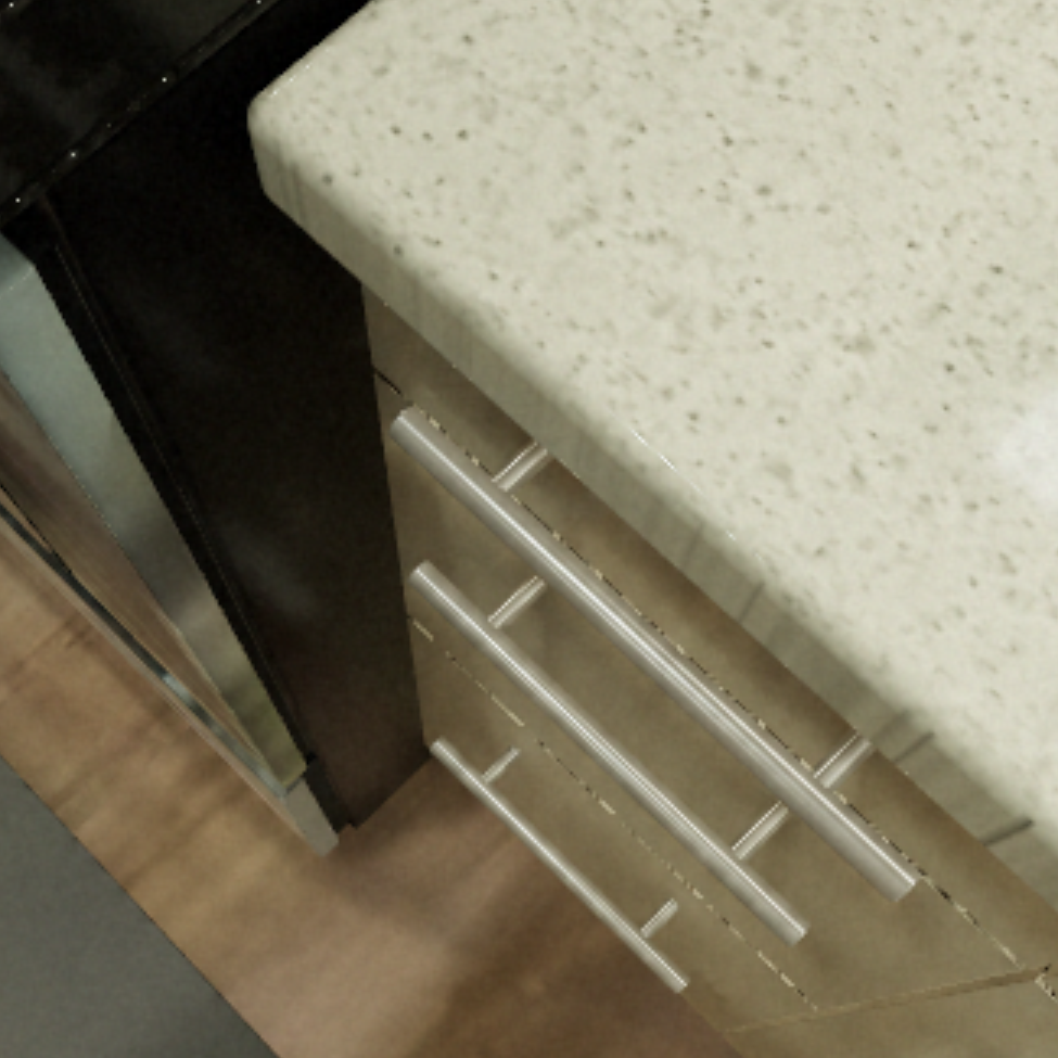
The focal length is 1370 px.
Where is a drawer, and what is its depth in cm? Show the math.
Location: (639, 893)
Edge pixels: (417, 683), (768, 1021)
Apparent span = √((768 − 417)² + (1021 − 683)²) = 487 px
Physical span ≈ 30.7 cm
Distance = focal length × physical span / apparent span = 1370 × 30.7 / 487 = 86.4 cm
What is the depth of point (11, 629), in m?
1.223
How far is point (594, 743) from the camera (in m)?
0.518
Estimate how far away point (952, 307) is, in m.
0.322
